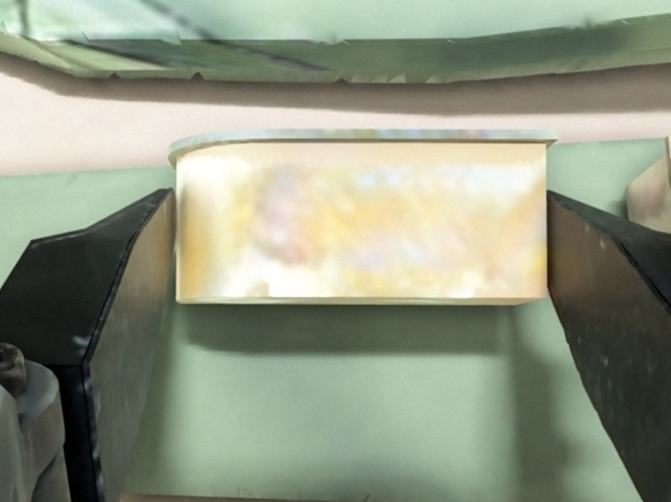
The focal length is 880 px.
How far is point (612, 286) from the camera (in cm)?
9.9
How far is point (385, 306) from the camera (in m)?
0.15
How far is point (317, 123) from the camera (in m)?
0.17
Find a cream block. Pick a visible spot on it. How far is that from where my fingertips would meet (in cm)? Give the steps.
Where the fingertips would meet: at (352, 204), depth: about 13.5 cm
Cream block: at (404, 212), depth: about 12.4 cm
Ahead = object depth - fingertip depth = 12.4 - 13.5 = -1.1 cm
Right of the fingertips: about 0.6 cm
Down from the fingertips: about 0.2 cm
Total distance = sqrt(ahead^2 + right^2 + down^2) = sqrt((-1.1)^2 + 0.6^2 + 0.2^2) = 1.3 cm
